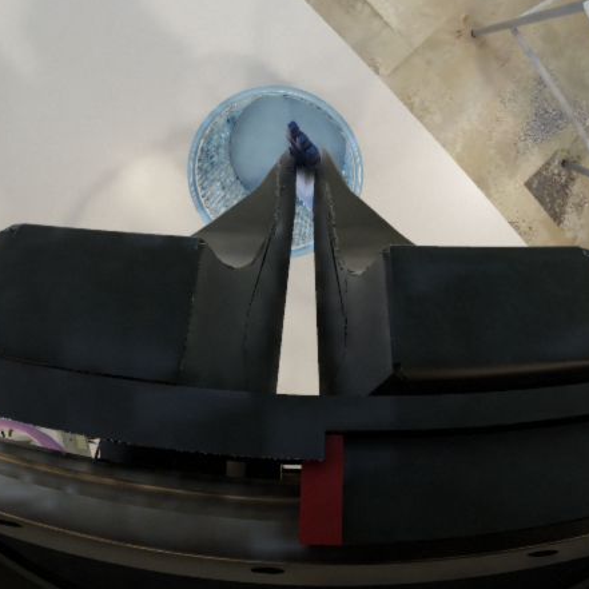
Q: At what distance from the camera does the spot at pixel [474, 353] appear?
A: about 35mm
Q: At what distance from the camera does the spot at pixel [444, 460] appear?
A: about 34mm
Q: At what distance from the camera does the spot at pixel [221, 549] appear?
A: about 37mm
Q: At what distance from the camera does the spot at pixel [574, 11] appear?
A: about 645mm
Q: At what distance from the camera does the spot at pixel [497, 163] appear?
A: about 1346mm
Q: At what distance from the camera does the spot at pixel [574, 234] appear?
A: about 1420mm
